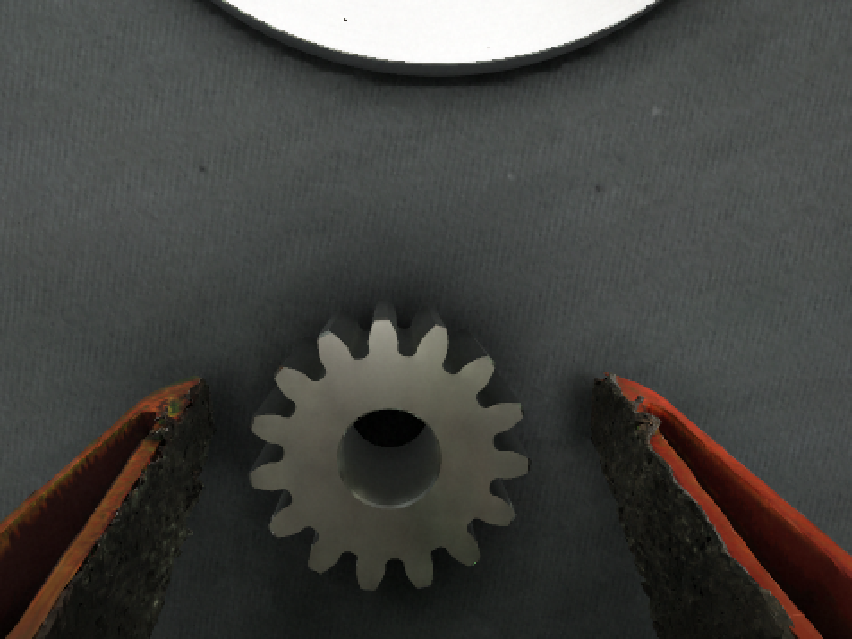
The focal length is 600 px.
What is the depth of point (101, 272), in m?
0.112
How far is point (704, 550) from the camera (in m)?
0.065
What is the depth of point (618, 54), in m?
0.109
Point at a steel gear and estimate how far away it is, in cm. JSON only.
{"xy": [426, 494], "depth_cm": 9.0}
